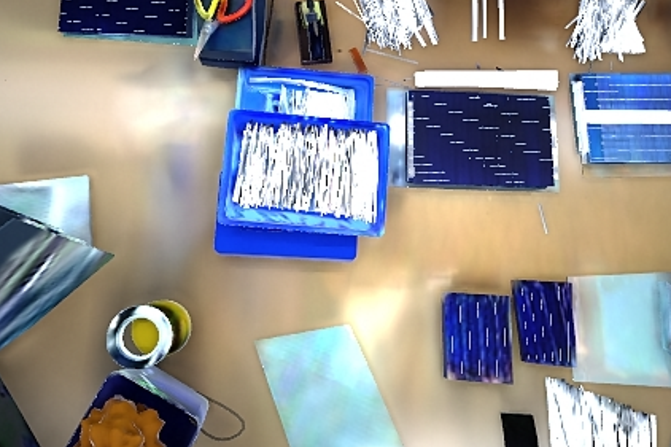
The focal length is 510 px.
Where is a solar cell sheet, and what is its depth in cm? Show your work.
Position in the image: (444, 120)
Edges: (408, 138), (556, 141)
Size in the image = √((556 - 408)² + (141 - 138)²) = 148 px
True size ≈ 33.6 cm
Depth = focal length × true size / size in the image = 510 × 33.6 / 148 = 115.8 cm
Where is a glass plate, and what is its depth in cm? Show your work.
Position in the image: (326, 380)
Edges: (283, 427), (380, 394)
Size in the image = √((380 - 283)² + (427 - 394)²) = 102 px
True size ≈ 21.1 cm
Depth = focal length × true size / size in the image = 510 × 21.1 / 102 = 105.5 cm
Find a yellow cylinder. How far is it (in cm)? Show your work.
Position in the image: (170, 323)
Edges: (134, 305), (161, 359)
Size in the image = √((161 - 134)² + (359 - 305)²) = 60 px
True size ≈ 11.4 cm
Depth = focal length × true size / size in the image = 510 × 11.4 / 60 = 96.9 cm
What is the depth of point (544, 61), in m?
1.224
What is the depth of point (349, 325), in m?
1.092
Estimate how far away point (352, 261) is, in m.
1.118
